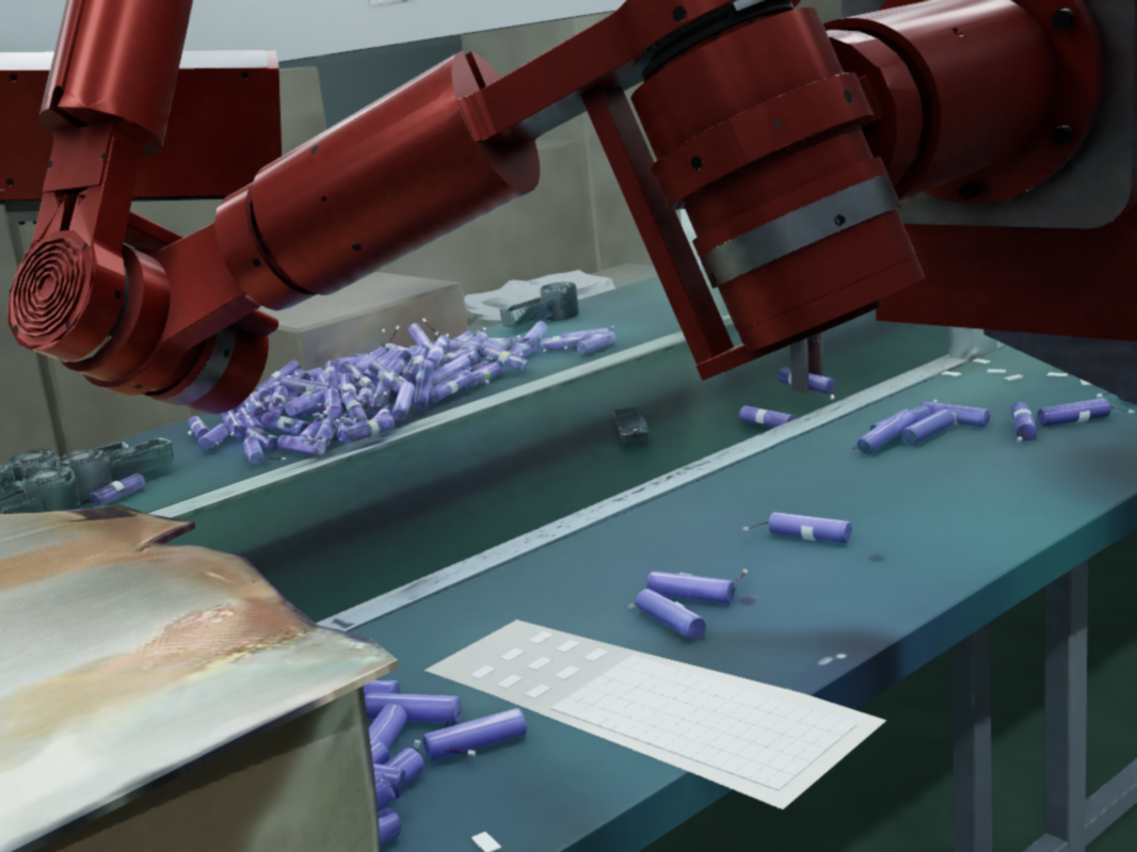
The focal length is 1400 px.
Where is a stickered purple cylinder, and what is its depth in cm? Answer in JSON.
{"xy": [1077, 413], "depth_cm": 135.7}
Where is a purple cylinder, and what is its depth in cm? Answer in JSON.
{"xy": [656, 581], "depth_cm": 109.9}
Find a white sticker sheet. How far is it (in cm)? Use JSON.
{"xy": [665, 703], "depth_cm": 94.2}
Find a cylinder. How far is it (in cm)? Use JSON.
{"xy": [435, 705], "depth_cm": 95.0}
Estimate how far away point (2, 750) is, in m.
0.59
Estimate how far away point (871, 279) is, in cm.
51.5
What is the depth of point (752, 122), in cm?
50.9
